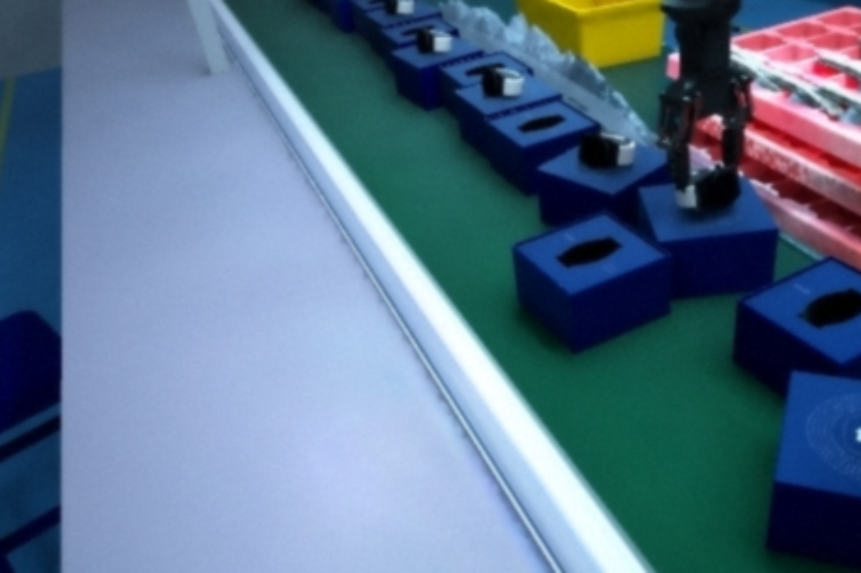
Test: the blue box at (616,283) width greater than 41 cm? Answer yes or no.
No.
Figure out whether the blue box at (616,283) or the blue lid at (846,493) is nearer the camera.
blue lid
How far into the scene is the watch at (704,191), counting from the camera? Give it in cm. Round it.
84
